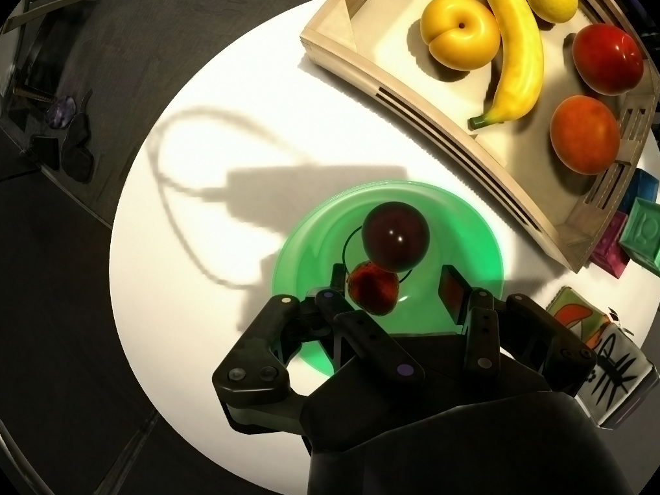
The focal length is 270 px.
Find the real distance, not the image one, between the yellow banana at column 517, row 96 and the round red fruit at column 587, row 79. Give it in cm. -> 12 cm
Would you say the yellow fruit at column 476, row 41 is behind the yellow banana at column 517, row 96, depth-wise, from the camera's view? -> no
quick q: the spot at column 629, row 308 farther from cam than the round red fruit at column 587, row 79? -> yes
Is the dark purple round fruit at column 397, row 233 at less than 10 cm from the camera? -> no
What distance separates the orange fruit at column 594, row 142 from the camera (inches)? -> 5 in
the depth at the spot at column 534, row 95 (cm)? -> 15 cm
